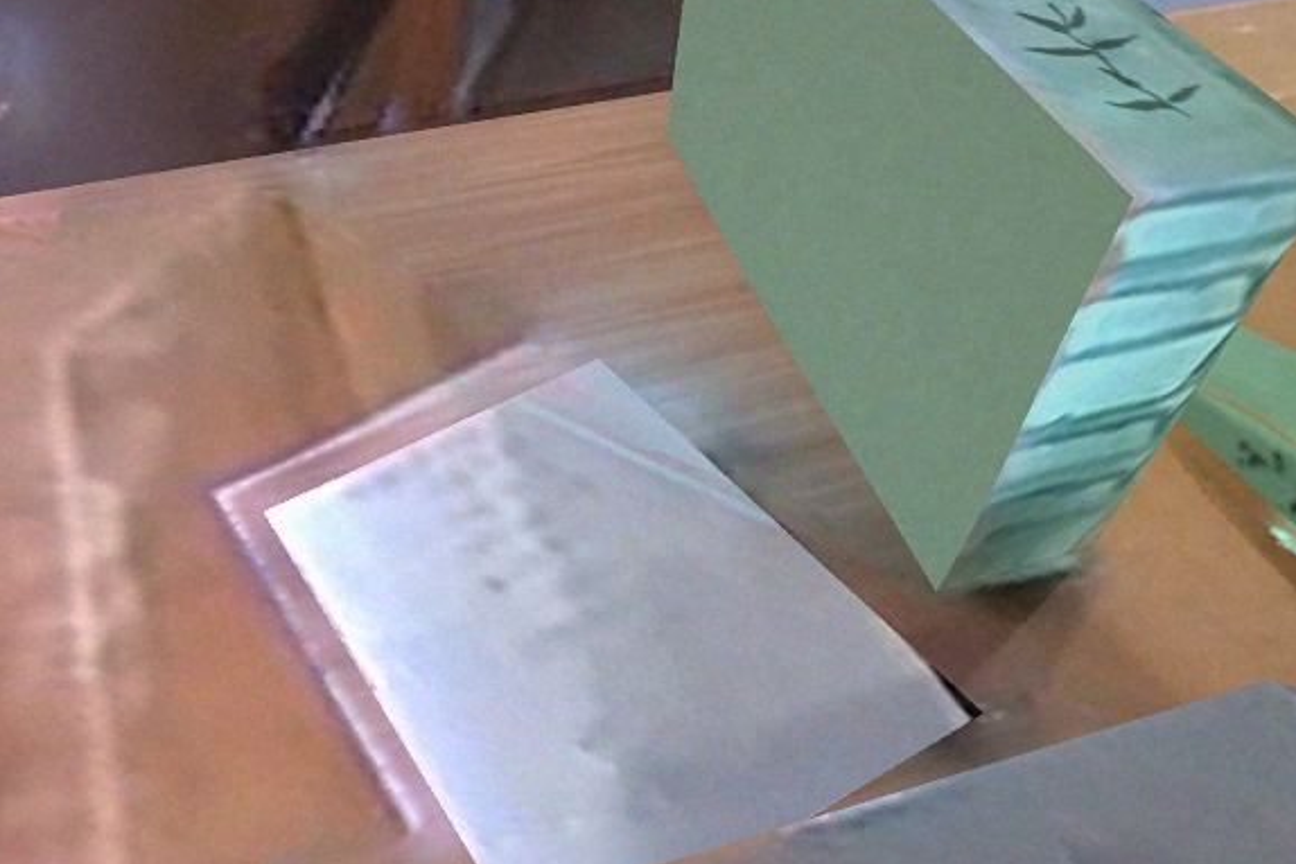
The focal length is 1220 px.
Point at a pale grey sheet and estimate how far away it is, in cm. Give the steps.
Location: (649, 655)
Endpoints: (404, 745), (775, 521)
Apparent size = √((775 − 404)² + (745 − 521)²) = 433 px
Physical size ≈ 13.8 cm
Depth = focal length × physical size / apparent size = 1220 × 13.8 / 433 = 38.9 cm
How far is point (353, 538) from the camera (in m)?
0.380
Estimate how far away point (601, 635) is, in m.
0.364
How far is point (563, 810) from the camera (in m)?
0.326
